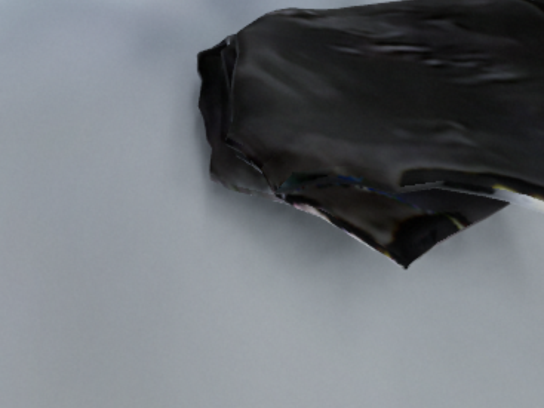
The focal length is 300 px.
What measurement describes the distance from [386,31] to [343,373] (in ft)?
0.607

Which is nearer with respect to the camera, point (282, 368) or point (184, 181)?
point (282, 368)

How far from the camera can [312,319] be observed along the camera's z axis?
0.182 m

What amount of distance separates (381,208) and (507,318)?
0.334 ft

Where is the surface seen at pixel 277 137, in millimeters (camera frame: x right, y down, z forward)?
(0, -34, 147)

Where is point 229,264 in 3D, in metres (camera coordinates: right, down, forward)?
(-0.029, 0.033, 0.184)

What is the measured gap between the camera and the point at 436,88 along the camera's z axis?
170 millimetres

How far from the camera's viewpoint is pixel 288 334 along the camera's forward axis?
17.6cm

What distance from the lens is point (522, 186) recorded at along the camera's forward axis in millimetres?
149

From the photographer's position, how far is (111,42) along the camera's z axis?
247mm

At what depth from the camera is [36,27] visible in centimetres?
24.0

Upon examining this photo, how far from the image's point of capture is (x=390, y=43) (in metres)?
0.182

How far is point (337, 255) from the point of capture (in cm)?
19.9

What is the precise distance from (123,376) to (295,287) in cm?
10.0

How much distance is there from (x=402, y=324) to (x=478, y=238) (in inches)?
2.92

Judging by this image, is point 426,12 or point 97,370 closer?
point 97,370

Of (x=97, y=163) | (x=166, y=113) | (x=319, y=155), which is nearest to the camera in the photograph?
(x=319, y=155)

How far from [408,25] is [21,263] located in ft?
0.891

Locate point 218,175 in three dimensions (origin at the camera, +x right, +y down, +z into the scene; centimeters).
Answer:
(-3.6, -1.9, 18.4)

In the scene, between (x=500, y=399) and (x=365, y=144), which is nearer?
(x=365, y=144)

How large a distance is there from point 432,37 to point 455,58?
0.73 inches

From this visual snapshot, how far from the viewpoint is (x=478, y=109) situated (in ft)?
0.547

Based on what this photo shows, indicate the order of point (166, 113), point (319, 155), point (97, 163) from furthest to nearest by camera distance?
1. point (166, 113)
2. point (97, 163)
3. point (319, 155)
